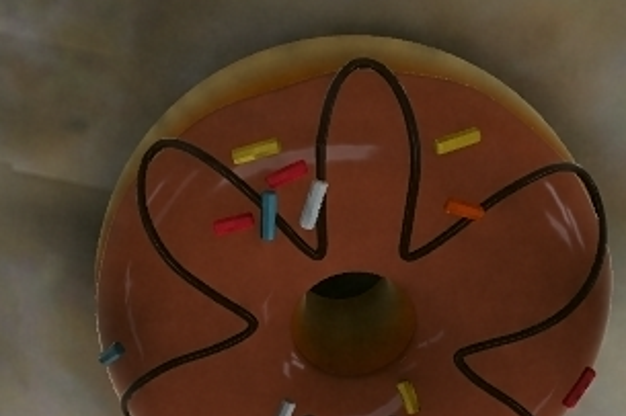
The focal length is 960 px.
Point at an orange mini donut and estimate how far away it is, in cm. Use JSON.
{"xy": [429, 384], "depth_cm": 9.9}
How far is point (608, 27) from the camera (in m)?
0.107
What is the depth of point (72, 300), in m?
0.121
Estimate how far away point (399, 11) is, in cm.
10.6
